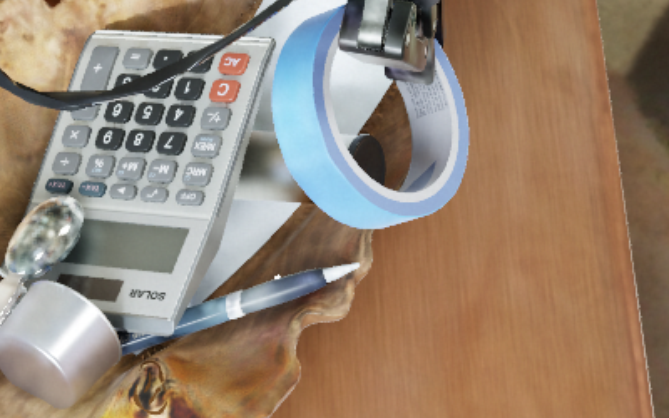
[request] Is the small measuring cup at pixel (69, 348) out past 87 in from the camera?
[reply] no
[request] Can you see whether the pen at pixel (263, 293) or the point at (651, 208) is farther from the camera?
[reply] the point at (651, 208)
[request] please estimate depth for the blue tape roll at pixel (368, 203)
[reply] 39.9 in
